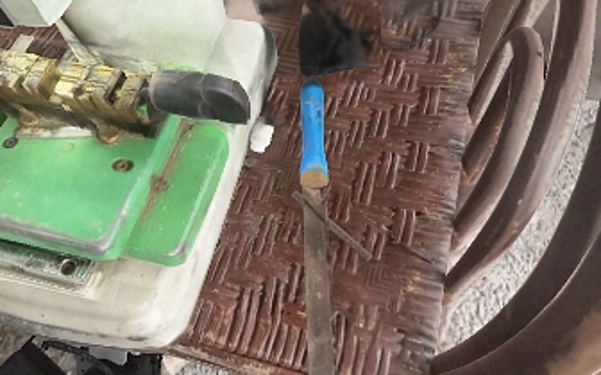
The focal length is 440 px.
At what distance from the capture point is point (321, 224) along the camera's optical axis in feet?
1.18

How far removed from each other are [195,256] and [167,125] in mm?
97

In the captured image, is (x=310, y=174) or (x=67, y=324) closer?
(x=67, y=324)

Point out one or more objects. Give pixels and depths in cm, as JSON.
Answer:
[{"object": "black wedge", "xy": [324, 50], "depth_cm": 43.4}]

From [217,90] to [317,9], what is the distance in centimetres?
25.3

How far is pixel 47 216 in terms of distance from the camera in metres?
0.27

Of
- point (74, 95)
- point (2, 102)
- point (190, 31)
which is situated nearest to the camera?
point (74, 95)

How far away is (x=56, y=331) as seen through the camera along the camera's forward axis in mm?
299

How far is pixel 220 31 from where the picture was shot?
1.365ft

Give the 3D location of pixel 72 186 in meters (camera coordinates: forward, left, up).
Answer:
(0.282, 0.148, 0.002)

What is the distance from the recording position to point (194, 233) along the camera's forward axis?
29.5 cm

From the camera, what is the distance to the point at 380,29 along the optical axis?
1.502 feet

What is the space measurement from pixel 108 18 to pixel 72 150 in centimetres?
10.7

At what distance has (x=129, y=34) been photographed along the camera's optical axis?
336mm

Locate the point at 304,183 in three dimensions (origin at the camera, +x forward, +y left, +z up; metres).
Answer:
(0.377, -0.002, 0.005)

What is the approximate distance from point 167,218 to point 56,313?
0.324 ft

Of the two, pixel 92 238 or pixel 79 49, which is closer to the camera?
pixel 92 238

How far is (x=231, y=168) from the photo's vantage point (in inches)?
14.56
